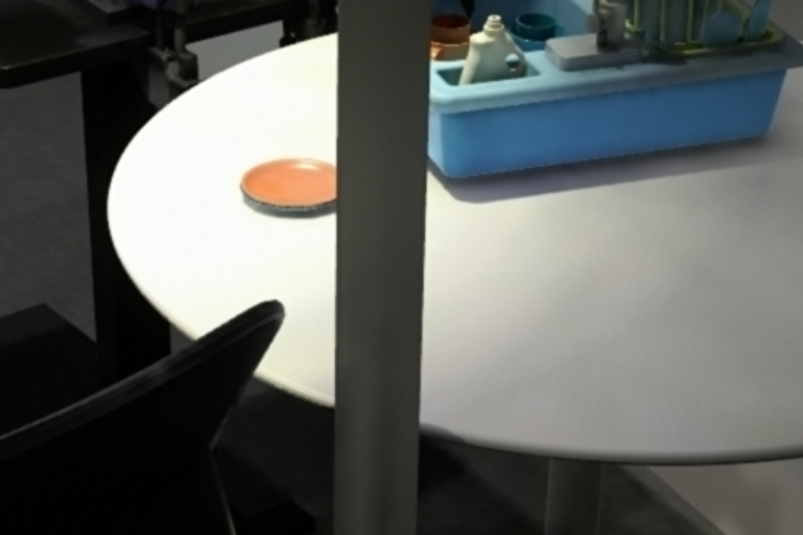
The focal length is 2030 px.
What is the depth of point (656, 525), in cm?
325.9
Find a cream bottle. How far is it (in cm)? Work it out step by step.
Location: (490, 61)
Opposite edges: (466, 59), (522, 52)
Apparent size = sqrt((522 - 466)**2 + (59 - 52)**2) = 56 px
Real size ~ 5.3 cm
Depth = focal length * real size / apparent size = 2030 * 5.3 / 56 = 192.1 cm
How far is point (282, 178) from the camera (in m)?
1.894
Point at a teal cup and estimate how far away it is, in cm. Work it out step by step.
Location: (529, 25)
Opposite edges: (517, 26), (556, 26)
Apparent size = 556 - 517 = 39 px
Real size ~ 3.9 cm
Depth = focal length * real size / apparent size = 2030 * 3.9 / 39 = 203.0 cm
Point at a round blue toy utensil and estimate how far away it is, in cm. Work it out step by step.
Location: (728, 26)
Opposite edges: (700, 29), (740, 29)
Apparent size = 740 - 700 = 40 px
Real size ~ 4.0 cm
Depth = focal length * real size / apparent size = 2030 * 4.0 / 40 = 203.0 cm
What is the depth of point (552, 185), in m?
1.901
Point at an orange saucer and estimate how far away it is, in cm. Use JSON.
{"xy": [288, 173], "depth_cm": 190.3}
